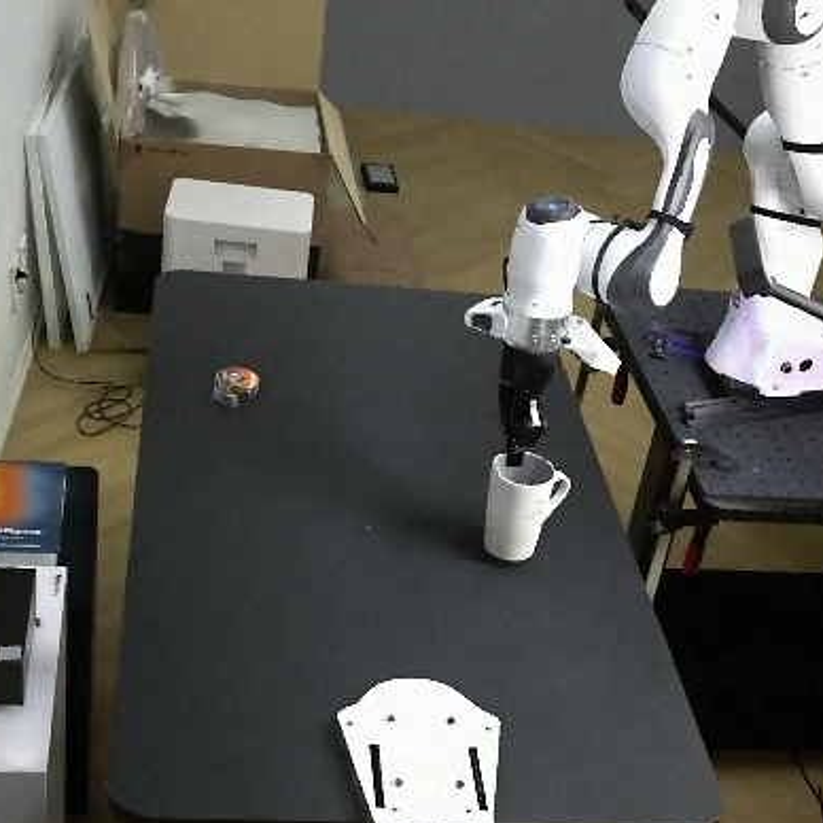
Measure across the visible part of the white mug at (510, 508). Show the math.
True span ≈ 14.3 cm
Edges: (487, 550), (540, 457)
Span in the image = √((540 - 487)² + (550 - 457)²) = 107 px
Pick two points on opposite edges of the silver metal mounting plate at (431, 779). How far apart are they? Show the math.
True span ≈ 16.0 cm
Edges: (352, 777), (496, 777)
Span in the image = 496 - 352 = 144 px
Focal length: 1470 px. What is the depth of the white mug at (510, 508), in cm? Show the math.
Distance from the camera = focal length · true span / span in the image = 1470 · 14.3 / 107 = 196.5 cm
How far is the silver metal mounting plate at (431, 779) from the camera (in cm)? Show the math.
Distance from the camera = focal length · true span / span in the image = 1470 · 16.0 / 144 = 163.3 cm
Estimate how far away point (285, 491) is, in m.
2.067
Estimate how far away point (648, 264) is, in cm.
178.6
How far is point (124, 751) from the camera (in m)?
1.607
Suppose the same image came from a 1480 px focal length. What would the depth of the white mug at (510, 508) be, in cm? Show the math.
Distance from the camera = focal length · true span / span in the image = 1480 · 14.3 / 107 = 197.8 cm
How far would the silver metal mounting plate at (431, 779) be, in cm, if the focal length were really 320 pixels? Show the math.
Distance from the camera = focal length · true span / span in the image = 320 · 16.0 / 144 = 35.6 cm
